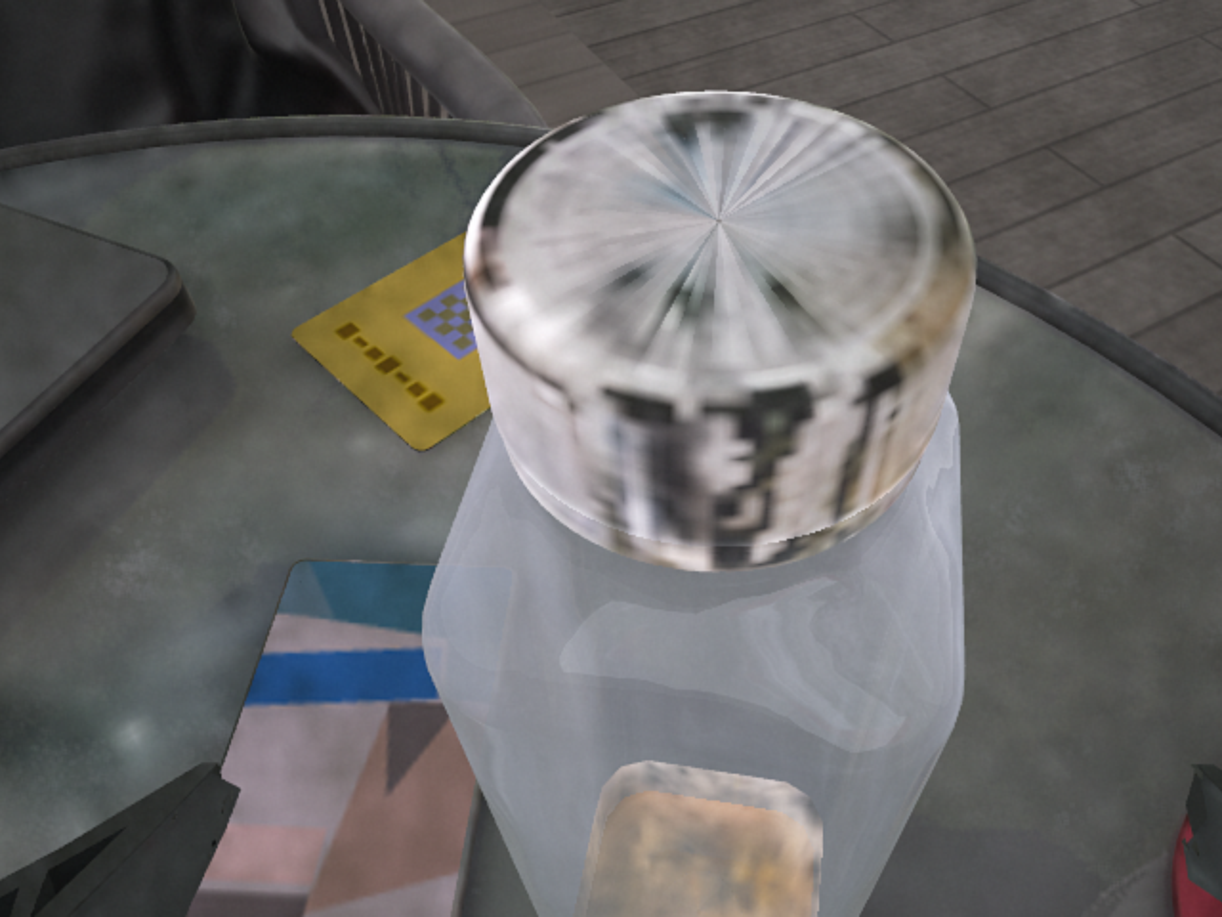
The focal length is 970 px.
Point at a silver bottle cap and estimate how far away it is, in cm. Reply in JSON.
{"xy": [686, 442], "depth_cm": 6.0}
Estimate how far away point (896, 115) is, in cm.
175.9
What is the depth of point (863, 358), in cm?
6.1
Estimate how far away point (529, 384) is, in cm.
6.3
